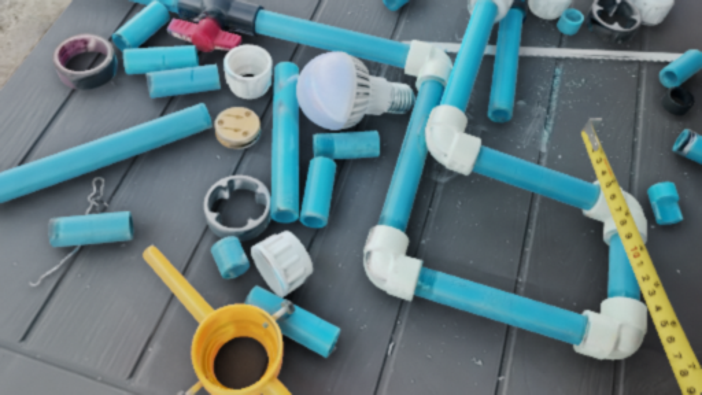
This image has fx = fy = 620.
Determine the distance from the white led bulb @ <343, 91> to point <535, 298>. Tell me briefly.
Roughly 21.4 centimetres in a straight line.
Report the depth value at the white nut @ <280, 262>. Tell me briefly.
The camera is 42.1 centimetres from the white nut @ <280, 262>.
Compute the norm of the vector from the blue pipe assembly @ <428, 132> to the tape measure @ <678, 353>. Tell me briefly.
Roughly 22.7 centimetres in a straight line.
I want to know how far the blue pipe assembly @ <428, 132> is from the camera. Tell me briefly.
Its depth is about 48.3 centimetres.
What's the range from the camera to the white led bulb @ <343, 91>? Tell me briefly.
The white led bulb @ <343, 91> sits about 47.9 centimetres away.
